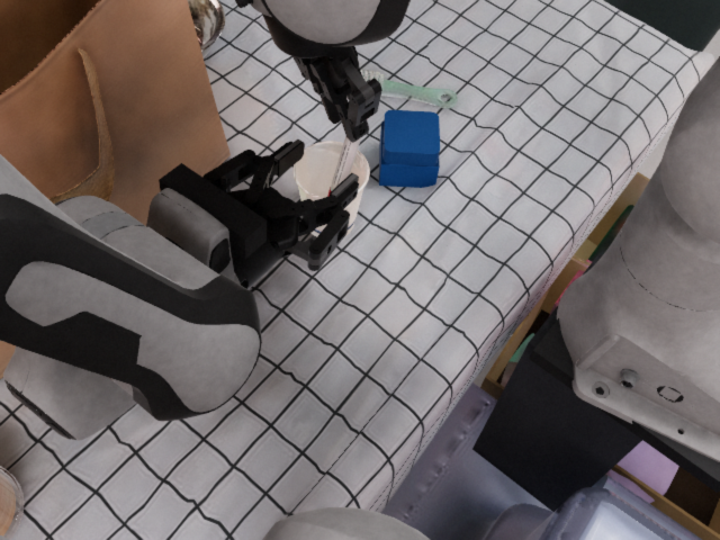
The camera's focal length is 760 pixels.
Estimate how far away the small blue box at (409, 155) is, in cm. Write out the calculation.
Real size ≈ 8.3 cm
Endpoints: (409, 110), (409, 186)
Size in pixels = 186 - 110 = 76 px
Depth = focal length * real size / size in pixels = 760 * 8.3 / 76 = 83.0 cm
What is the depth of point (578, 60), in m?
0.960
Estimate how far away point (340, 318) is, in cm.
75.8
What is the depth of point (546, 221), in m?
0.835
